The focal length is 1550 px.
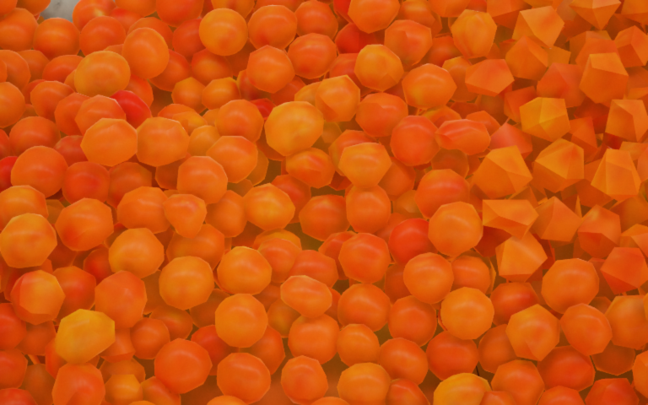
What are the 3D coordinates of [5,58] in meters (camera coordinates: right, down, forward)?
(-0.192, -0.087, 0.933)

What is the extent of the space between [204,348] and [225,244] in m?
0.072

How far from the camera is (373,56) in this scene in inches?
35.15

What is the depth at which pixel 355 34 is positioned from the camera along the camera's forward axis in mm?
939

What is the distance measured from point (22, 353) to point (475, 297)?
0.818 feet

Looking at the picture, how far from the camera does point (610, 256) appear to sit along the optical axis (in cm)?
82.7

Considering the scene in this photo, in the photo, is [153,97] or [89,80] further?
[153,97]

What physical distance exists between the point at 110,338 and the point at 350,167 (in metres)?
0.165

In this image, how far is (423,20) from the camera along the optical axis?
3.040 ft

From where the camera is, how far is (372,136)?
89.4cm

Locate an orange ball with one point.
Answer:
(140,50)

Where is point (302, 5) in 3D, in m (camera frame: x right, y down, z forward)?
(-0.013, -0.121, 0.954)

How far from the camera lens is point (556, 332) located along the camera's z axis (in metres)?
0.824

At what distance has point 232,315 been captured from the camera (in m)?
0.822

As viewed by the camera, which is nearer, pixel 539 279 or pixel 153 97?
pixel 539 279

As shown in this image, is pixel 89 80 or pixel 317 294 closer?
pixel 317 294

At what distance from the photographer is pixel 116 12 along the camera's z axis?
0.982 metres

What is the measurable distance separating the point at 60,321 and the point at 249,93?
0.192 metres
